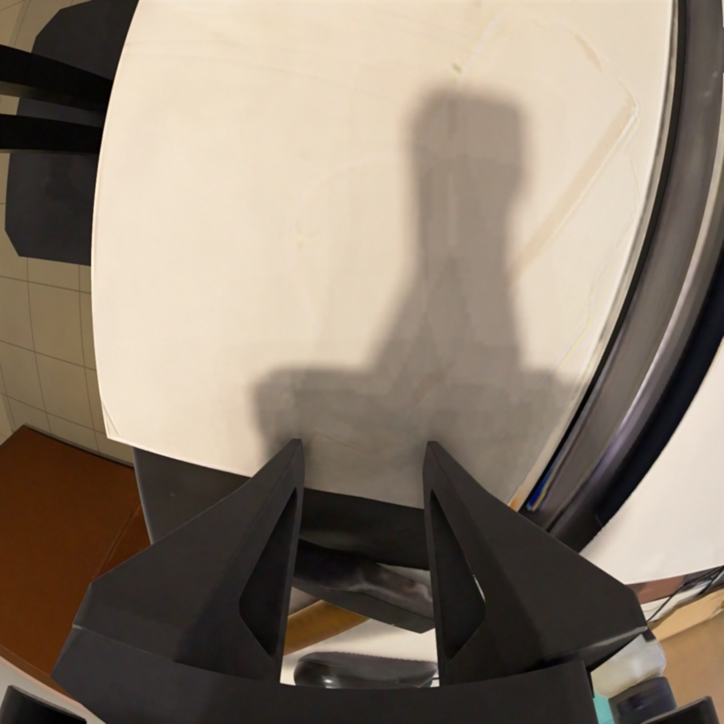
fingertips to point (547, 164) = 0.099 meters
point (542, 415) left or right of hand = right
gripper translation to point (328, 14) = 0.009 meters to the left, 0.123 meters up and 0.016 meters forward
axial distance tip to point (542, 415) = 0.006 meters
vertical aim offset for point (542, 415), gripper frame = 0.010 meters up
